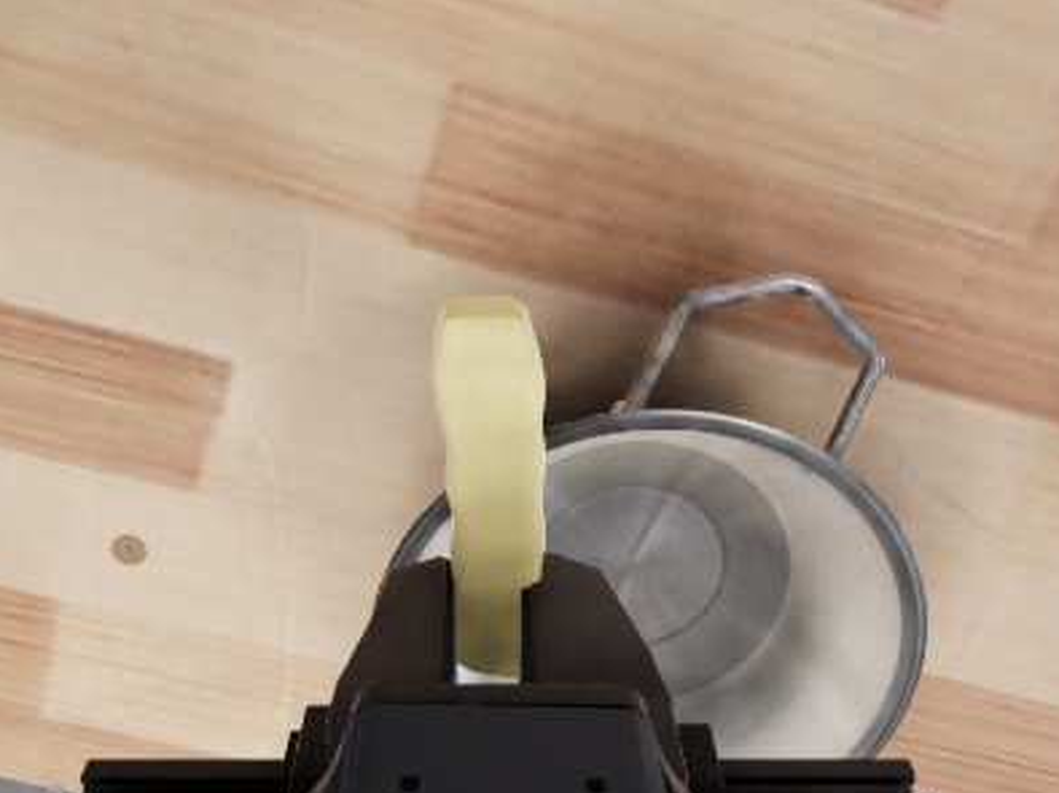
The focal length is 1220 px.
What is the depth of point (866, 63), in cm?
20.2
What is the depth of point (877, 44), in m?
0.201
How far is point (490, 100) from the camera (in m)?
0.205
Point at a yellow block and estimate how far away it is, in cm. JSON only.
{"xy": [495, 482], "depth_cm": 16.4}
